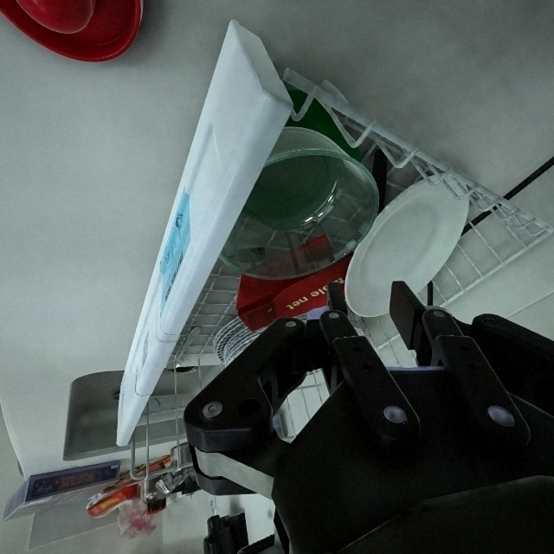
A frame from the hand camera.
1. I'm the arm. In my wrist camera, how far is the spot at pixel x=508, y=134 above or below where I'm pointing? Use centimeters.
Up: 10.0 centimetres
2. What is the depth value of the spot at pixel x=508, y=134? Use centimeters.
About 35.5 centimetres
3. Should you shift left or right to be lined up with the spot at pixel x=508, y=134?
Right
